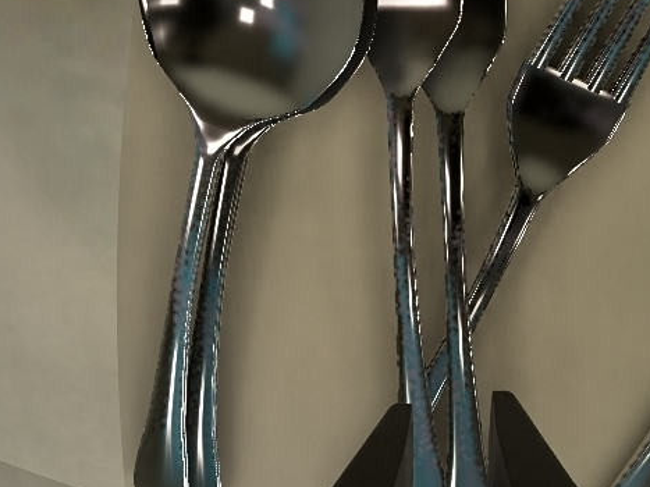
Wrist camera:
**camera to the silver fork at x=446, y=86 distance pls
I need it in centimeters. A rough figure will do. Digits only.**
15

**What's the depth to the surface at x=607, y=276? I need it in centimeters. A rough figure will do. Digits only.**
17

**Compared with the surface at x=351, y=4, is the surface at x=386, y=402 closer to the camera? True or false?**
False.

**does the camera sit more than 9 cm from the surface at x=259, y=295
True or false?**
True.

**Estimate the distance from the camera to the surface at x=610, y=181. I need it in centimeters. A rough figure will do. Digits only.**
16

**I want to know how far the surface at x=412, y=11 is from the camera. I need it in centimeters. A rough figure will do. Digits only.**
14

